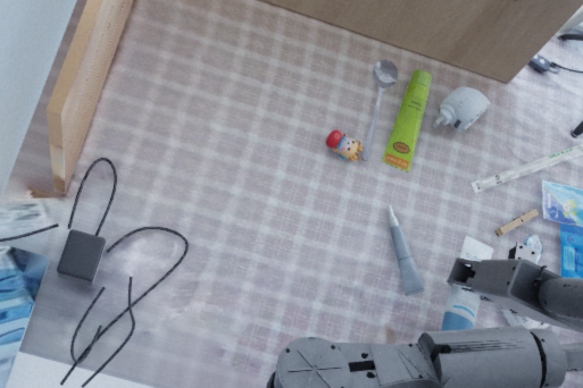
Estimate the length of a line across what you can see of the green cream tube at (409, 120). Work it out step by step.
Real size ≈ 12.6 cm
Opposite edges: (394, 166), (422, 85)
Size in the image = sqrt((422 - 394)^2 + (166 - 85)^2) = 86 px
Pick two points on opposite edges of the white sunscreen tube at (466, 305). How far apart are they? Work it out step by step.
Real size ≈ 4.0 cm
Opposite edges: (447, 299), (477, 309)
Size in the image = sqrt((477 - 447)^2 + (309 - 299)^2) = 32 px
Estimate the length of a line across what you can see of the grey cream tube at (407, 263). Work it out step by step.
Real size ≈ 9.5 cm
Opposite edges: (398, 224), (415, 293)
Size in the image = sqrt((415 - 398)^2 + (293 - 224)^2) = 71 px
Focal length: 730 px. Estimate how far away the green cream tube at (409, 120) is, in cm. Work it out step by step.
Depth = focal length * real size / size in the image = 730 * 12.6 / 86 = 107.0 cm
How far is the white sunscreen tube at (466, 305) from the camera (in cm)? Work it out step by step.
Depth = focal length * real size / size in the image = 730 * 4.0 / 32 = 91.2 cm
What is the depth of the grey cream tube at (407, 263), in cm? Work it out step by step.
Depth = focal length * real size / size in the image = 730 * 9.5 / 71 = 97.7 cm
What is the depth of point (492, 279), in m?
0.798
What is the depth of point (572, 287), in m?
0.702
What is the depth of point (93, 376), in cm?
85.6
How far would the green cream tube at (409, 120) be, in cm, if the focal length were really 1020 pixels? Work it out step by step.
Depth = focal length * real size / size in the image = 1020 * 12.6 / 86 = 149.4 cm
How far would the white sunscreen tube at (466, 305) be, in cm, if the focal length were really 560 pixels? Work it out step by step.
Depth = focal length * real size / size in the image = 560 * 4.0 / 32 = 70.0 cm
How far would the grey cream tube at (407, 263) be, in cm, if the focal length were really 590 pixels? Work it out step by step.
Depth = focal length * real size / size in the image = 590 * 9.5 / 71 = 78.9 cm
